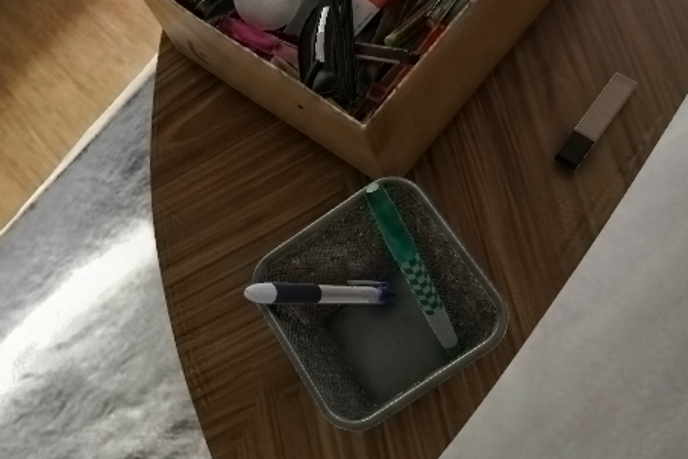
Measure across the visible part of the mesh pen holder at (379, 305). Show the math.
Real span ≈ 10.0 cm
Edge pixels: (321, 218), (434, 387)
Apparent span = √((434 − 321)² + (387 − 218)²) = 203 px
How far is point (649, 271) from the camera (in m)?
0.704
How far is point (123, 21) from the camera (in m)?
1.710
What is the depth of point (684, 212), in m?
0.707
